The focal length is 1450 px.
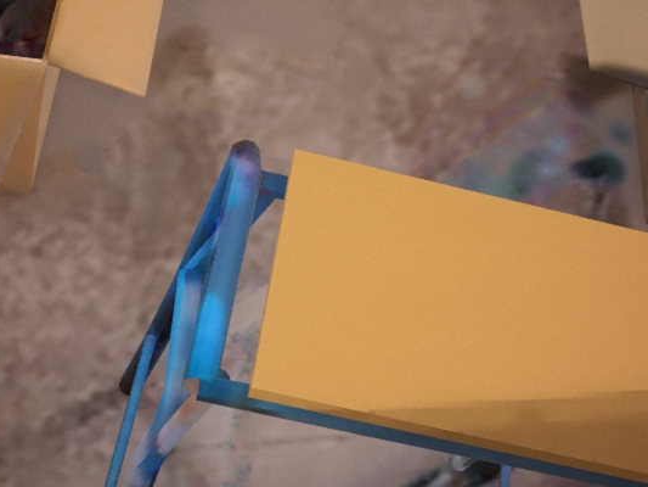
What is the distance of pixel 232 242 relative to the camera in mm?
998

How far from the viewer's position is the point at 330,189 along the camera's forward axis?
3.349ft

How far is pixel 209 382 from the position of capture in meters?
0.93

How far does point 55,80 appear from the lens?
1615 mm

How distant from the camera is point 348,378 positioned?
3.088 ft

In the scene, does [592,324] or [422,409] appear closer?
[422,409]

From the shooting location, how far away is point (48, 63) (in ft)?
4.57

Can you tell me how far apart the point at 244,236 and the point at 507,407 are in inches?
8.46

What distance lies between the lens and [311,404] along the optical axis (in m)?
0.93

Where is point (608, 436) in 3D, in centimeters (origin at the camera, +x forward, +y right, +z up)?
(96.3, 18.9, -12.8)

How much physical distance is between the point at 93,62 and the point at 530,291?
21.59 inches

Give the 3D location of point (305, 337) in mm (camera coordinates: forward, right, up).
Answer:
(950, -12, -62)

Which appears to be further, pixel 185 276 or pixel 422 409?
pixel 185 276

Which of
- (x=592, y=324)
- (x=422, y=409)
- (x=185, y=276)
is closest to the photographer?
(x=422, y=409)

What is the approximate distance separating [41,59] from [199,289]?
442 millimetres

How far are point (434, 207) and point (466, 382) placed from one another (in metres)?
0.14

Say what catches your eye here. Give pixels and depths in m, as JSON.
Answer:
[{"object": "yellow-orange rectangular slab", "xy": [355, 291], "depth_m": 0.979}]

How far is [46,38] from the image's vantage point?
145.3cm
